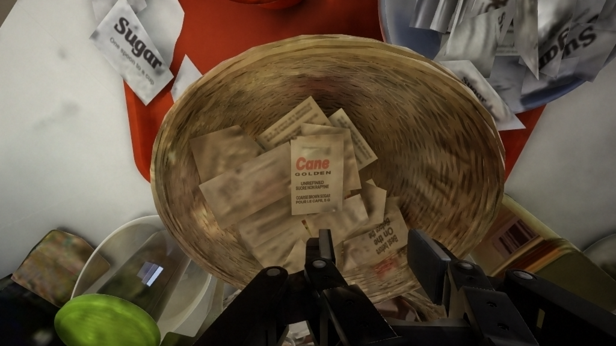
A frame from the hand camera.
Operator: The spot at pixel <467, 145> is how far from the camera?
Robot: 163 mm.
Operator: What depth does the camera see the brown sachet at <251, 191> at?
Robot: 207 mm.
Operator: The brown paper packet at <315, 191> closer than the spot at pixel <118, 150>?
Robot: Yes.
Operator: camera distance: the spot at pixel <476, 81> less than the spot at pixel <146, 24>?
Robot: Yes.
